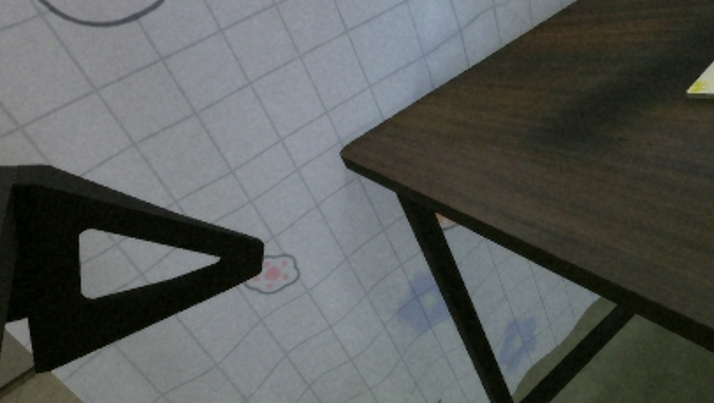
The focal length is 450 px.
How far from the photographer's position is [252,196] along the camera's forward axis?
1.799 ft

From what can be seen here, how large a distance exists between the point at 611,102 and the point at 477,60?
0.913 ft

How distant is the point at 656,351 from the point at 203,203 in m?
0.974

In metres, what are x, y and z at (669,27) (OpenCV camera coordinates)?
(0.356, -0.199, 0.486)

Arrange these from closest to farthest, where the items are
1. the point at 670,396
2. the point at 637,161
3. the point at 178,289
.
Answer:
the point at 178,289 → the point at 637,161 → the point at 670,396

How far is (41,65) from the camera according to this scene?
1.400 ft

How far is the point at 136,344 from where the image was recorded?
0.535 m

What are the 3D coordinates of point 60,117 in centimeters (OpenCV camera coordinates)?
(-28.2, -8.2, 44.1)

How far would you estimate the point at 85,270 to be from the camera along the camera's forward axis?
484 mm

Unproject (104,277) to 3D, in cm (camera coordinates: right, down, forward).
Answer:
(-26.2, 7.7, 49.1)

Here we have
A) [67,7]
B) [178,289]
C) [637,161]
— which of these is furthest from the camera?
[67,7]

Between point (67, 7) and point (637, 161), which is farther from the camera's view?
point (67, 7)

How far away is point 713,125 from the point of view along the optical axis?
1.055 feet

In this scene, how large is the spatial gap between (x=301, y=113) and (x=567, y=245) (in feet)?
1.191

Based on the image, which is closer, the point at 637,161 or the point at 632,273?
the point at 632,273

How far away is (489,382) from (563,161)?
20.23 inches

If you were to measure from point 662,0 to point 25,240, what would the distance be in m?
0.706

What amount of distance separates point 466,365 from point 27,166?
796 mm

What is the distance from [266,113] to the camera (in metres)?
0.534

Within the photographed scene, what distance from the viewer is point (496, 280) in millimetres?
817

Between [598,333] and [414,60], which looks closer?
[414,60]

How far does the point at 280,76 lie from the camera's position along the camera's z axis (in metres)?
0.531

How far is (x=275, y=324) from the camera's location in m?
0.622
